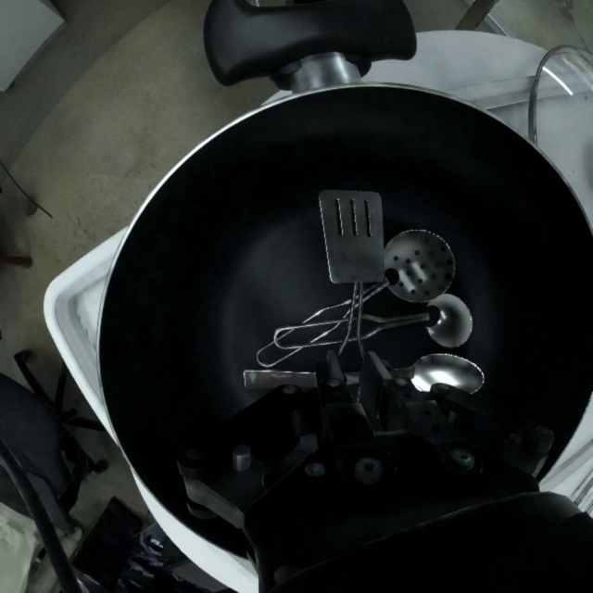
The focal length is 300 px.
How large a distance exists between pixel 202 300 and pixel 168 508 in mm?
128

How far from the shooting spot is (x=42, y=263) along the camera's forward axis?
90.3 cm

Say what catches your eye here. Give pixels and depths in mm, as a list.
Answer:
- small silver skimmer (420, 271): 188 mm
- small silver spatula (345, 251): 147 mm
- small silver ladle (454, 335): 188 mm

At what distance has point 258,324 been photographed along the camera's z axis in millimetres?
201

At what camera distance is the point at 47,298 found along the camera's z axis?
176 mm

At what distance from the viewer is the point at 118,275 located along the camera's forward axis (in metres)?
0.096

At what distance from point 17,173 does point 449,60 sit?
1.534 m

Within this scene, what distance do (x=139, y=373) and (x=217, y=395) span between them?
3.21 inches

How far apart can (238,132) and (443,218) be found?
0.486ft

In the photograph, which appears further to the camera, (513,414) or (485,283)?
(485,283)

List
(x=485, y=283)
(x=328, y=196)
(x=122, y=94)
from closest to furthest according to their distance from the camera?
(x=328, y=196), (x=485, y=283), (x=122, y=94)

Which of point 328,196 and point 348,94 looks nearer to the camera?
point 348,94

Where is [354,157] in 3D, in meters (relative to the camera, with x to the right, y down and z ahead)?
(0.033, -0.079, 0.155)

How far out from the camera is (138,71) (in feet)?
2.523

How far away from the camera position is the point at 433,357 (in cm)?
19.5

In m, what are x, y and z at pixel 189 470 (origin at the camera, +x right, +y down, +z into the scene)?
(-0.029, 0.047, 0.068)

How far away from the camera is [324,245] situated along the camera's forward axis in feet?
0.625

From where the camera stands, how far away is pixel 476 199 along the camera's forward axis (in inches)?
5.91
